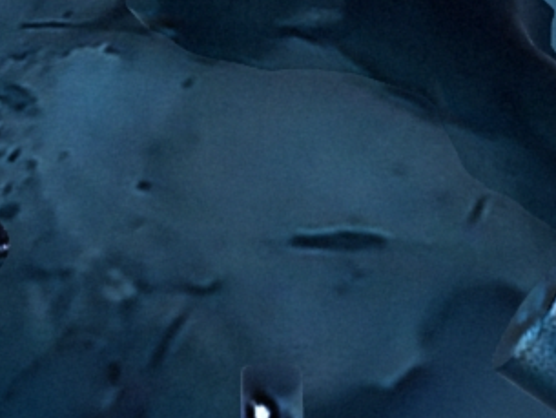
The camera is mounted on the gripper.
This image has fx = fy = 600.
Prompt: Now find how far the surface at (522,322) is from the surface at (285,44).
Response: approx 3.8 in

Prompt: At what distance from the camera does the surface at (285,44) appear?
Response: About 6.4 in.

Prompt: Depth estimate for the surface at (522,322), please.
Response: Looks like 4.6 in.

Prompt: By how much does the camera's distance to the surface at (473,143) exceed its distance to the surface at (542,349)?
Response: About 2.1 in further away.

Prompt: Tell me the distance between the camera and the surface at (493,137).
Response: 6.1 in.

